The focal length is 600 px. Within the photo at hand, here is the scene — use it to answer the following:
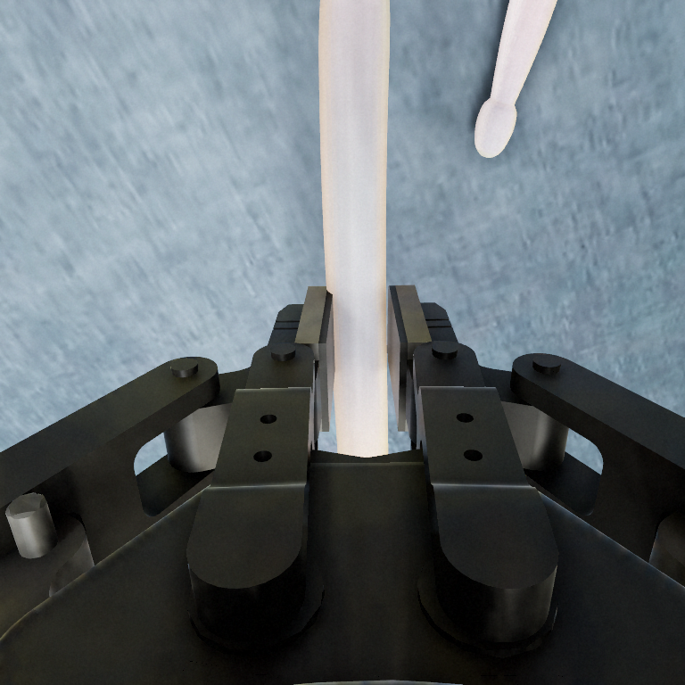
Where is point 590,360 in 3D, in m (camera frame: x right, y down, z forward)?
(0.109, 0.008, 0.264)

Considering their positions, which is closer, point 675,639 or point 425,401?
point 675,639

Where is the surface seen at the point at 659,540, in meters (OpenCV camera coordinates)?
(0.044, 0.027, 0.082)

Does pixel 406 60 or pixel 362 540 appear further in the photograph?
pixel 406 60

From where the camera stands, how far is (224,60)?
21.2 centimetres

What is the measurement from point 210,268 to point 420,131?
0.325 ft

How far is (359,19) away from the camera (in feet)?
0.394

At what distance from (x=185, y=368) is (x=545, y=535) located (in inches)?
2.79

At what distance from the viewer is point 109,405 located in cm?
10.2

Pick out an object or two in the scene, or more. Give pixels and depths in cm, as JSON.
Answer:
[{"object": "wooden stick", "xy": [342, 50], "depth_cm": 12.3}]

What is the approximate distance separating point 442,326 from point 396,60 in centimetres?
11.9

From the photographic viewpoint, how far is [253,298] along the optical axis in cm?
25.3

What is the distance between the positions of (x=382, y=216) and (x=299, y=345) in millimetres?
41

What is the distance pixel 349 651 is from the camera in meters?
0.061

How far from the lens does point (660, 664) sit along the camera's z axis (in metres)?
0.059

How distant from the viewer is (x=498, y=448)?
0.081m

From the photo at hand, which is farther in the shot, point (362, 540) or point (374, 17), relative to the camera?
point (374, 17)

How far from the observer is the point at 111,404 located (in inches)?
4.04
